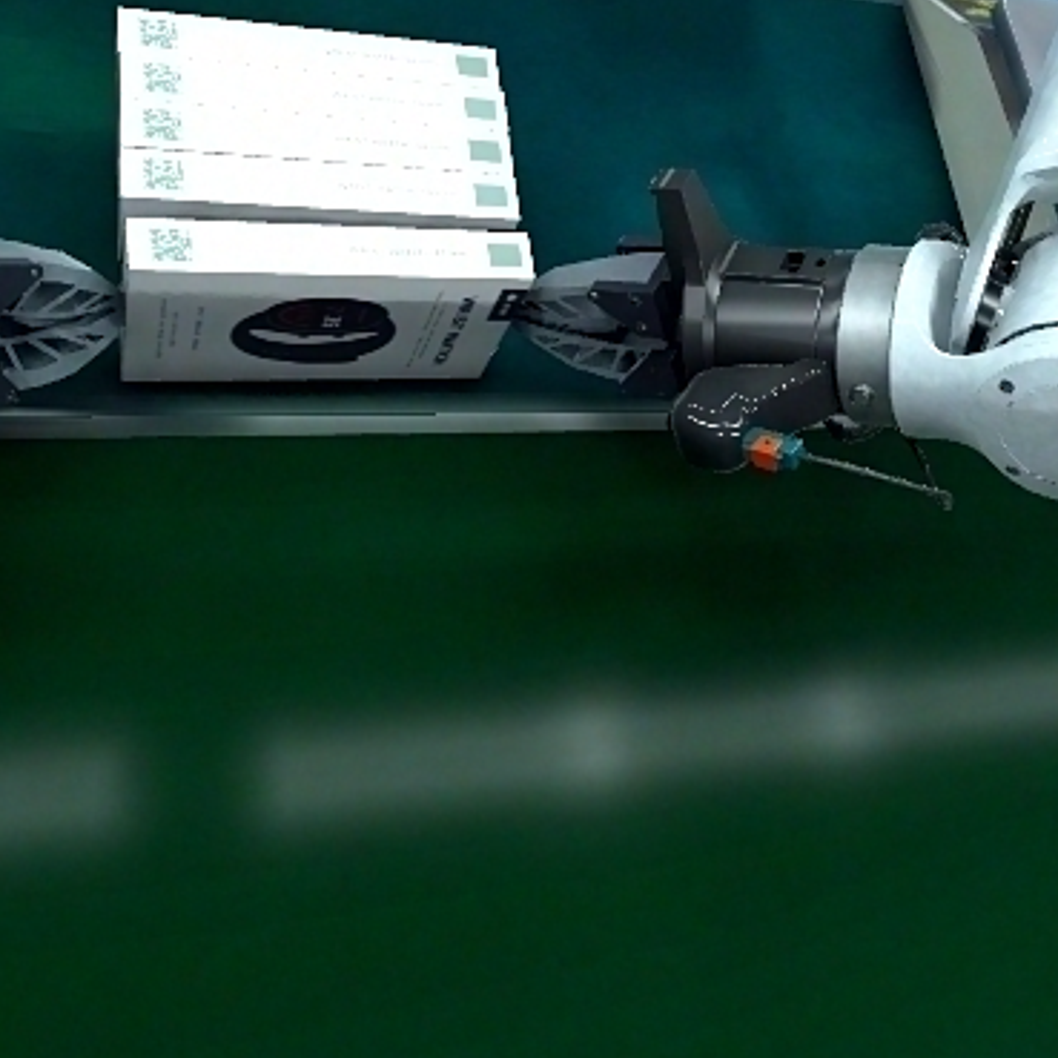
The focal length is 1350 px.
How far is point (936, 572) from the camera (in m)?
0.730
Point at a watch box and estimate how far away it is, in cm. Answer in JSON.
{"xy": [368, 47], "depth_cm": 60.7}
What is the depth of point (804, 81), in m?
0.844
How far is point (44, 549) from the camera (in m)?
0.564
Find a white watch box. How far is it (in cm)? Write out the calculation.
Pixel: (331, 328)
Edges: (123, 299), (523, 299)
Apparent size = 523 - 123 = 400 px
Actual size ≈ 16.3 cm
Depth = focal length × actual size / apparent size = 1350 × 16.3 / 400 = 55.0 cm
